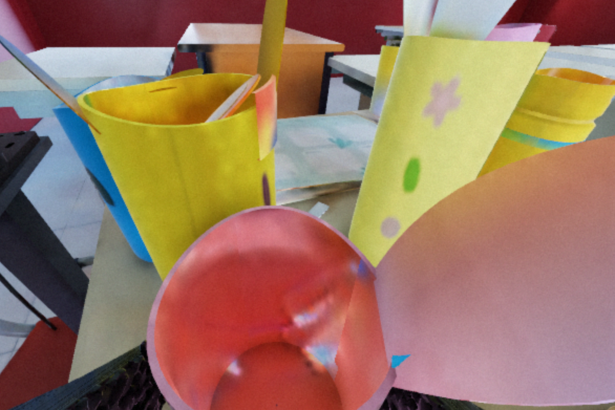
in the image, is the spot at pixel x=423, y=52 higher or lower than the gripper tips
In the image, the spot at pixel x=423, y=52 appears higher than the gripper tips.
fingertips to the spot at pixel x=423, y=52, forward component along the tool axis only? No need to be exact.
That'd be 5 centimetres.
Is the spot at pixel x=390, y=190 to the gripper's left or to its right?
Right, no doubt.
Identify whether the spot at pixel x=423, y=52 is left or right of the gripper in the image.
Should be right.
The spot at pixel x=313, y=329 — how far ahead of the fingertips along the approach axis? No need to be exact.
About 3 centimetres, forward only.
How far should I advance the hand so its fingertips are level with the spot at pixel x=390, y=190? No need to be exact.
Estimated 7 centimetres.
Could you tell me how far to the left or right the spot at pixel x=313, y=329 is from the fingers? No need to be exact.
For the spot at pixel x=313, y=329: 2 centimetres right.
